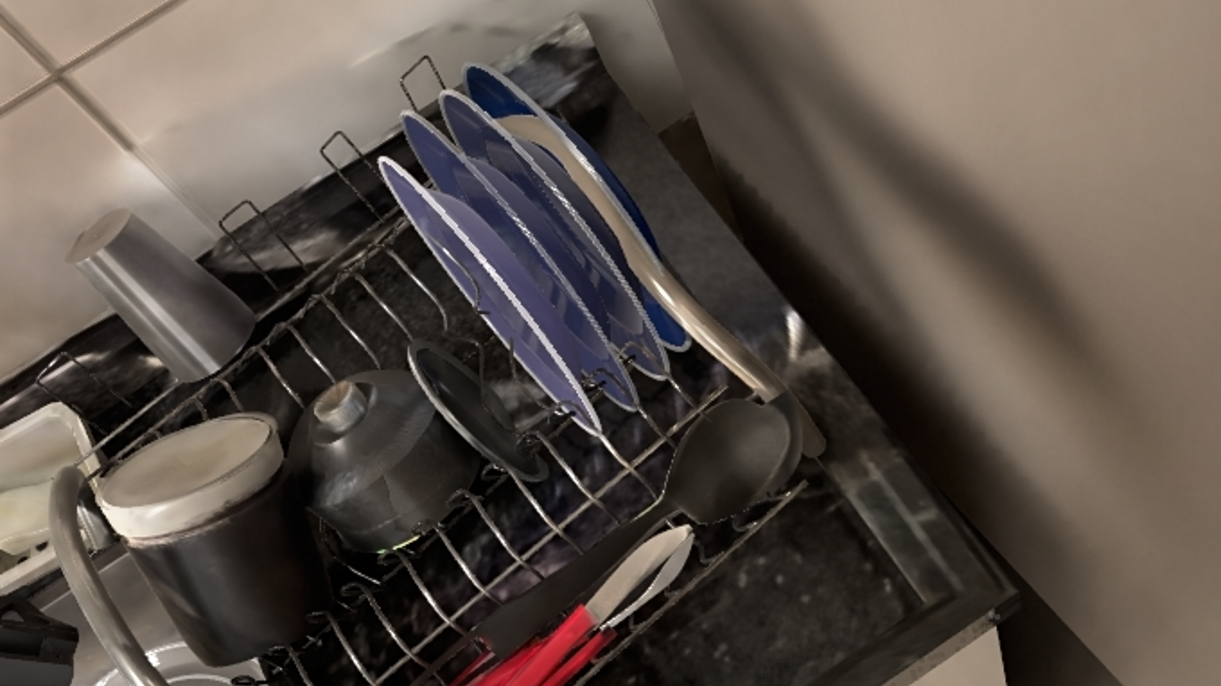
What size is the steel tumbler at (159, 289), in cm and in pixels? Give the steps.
Physical size ≈ 13.2 cm
Endpoints: (92, 222), (229, 359)
Size in pixels = √((229 − 92)² + (359 − 222)²) = 194 px
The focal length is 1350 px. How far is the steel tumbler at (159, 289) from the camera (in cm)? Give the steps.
Distance from the camera = focal length × physical size / size in pixels = 1350 × 13.2 / 194 = 91.9 cm
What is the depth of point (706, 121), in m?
1.059
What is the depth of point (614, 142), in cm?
108.2
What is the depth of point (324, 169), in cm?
105.7
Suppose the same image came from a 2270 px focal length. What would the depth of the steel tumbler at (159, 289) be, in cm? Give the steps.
Distance from the camera = focal length × physical size / size in pixels = 2270 × 13.2 / 194 = 154.5 cm
